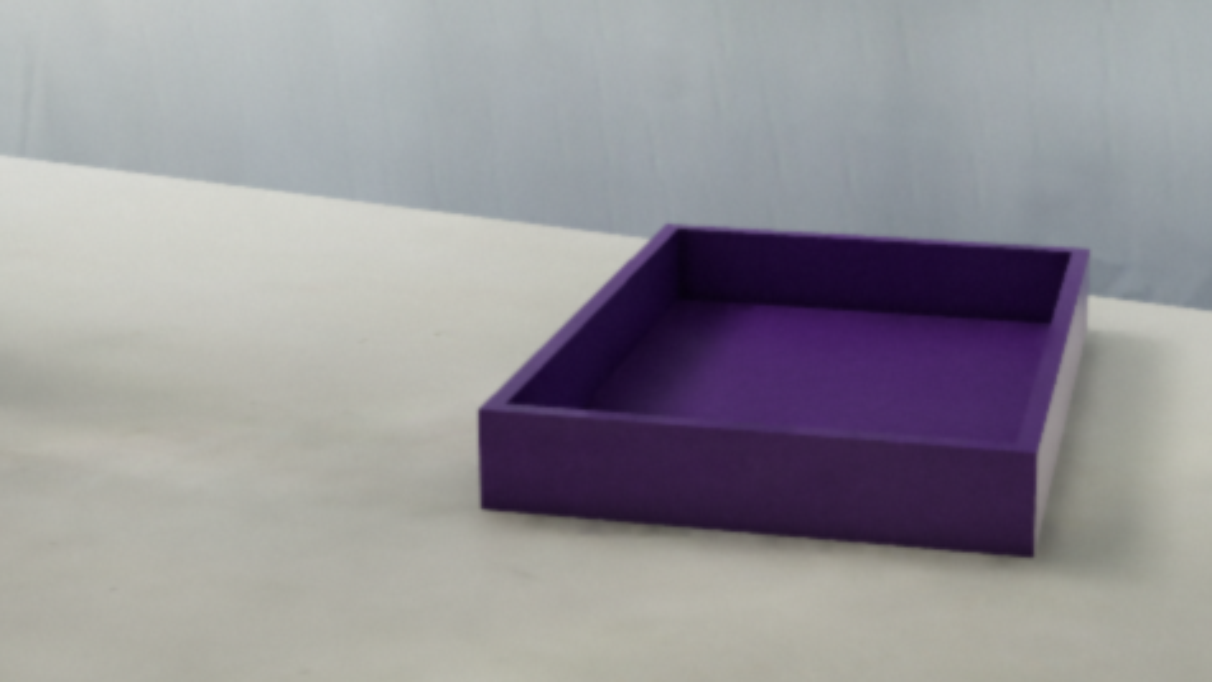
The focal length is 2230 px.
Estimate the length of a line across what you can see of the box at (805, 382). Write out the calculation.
Real size ≈ 20.8 cm
Edge pixels: (527, 359), (1069, 404)
Size in the image = sqrt((1069 - 527)^2 + (404 - 359)^2) = 544 px
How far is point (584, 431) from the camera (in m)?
0.80
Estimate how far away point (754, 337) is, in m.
1.01
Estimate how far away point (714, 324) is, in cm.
103.3
